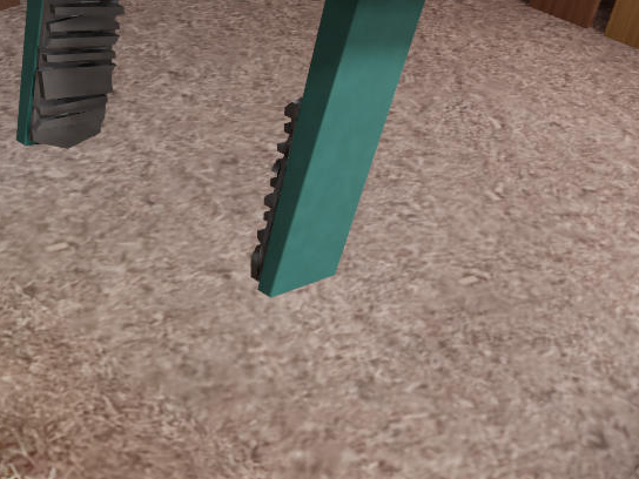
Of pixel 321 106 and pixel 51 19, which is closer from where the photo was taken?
pixel 321 106

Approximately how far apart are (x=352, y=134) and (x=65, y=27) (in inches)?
3.53

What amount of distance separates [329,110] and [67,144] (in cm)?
10.4

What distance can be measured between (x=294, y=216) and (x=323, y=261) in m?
0.02

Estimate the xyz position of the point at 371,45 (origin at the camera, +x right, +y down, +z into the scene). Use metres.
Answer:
(0.011, -0.040, 0.208)

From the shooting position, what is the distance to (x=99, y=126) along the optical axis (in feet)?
0.94

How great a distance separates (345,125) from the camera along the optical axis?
0.21m

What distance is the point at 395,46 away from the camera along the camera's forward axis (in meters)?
0.21

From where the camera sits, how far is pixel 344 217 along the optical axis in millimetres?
235

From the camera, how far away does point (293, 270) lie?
0.23 m

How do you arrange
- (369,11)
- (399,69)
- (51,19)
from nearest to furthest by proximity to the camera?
(369,11), (399,69), (51,19)

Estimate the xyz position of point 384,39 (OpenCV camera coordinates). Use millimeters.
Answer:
(14, -42, 210)

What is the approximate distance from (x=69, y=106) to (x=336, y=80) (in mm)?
99

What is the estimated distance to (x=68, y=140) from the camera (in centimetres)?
28.1

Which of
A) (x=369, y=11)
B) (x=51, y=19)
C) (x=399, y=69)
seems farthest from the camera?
(x=51, y=19)

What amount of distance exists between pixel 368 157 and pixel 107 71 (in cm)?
8.9

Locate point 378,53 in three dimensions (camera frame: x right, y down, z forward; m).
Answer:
(0.012, -0.039, 0.211)

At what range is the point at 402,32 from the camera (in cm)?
21.4

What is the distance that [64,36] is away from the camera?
0.26 meters

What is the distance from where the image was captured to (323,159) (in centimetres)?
21.5

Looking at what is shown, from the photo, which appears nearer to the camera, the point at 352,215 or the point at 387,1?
the point at 387,1

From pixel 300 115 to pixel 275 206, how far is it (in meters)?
0.02
